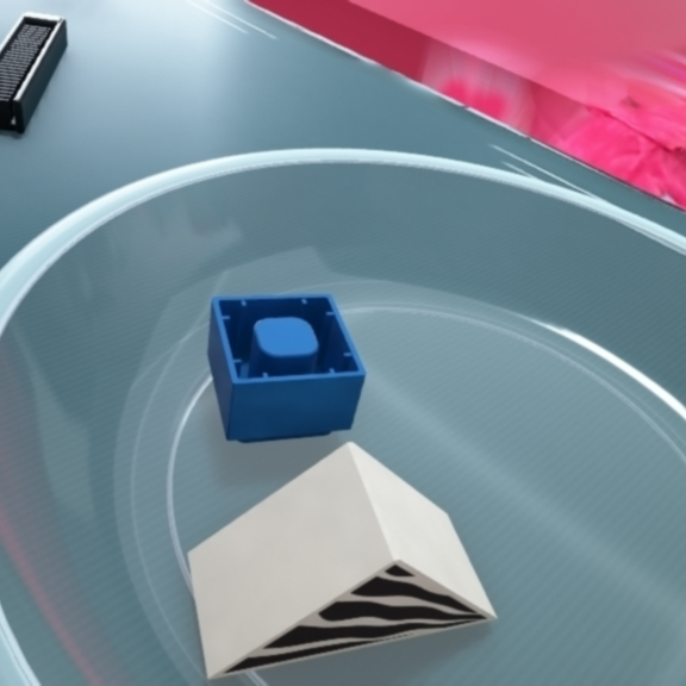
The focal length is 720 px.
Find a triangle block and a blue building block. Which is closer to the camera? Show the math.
Triangle block: at (375, 546), depth ≈ 12.6 cm
Blue building block: at (261, 356), depth ≈ 17.1 cm
Compare the depths: 12.6 < 17.1
Closer to the camera: triangle block
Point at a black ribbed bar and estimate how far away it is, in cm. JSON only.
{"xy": [38, 41], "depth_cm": 32.8}
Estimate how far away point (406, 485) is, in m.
0.16
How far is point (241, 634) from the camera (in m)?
0.13
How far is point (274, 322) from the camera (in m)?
0.18
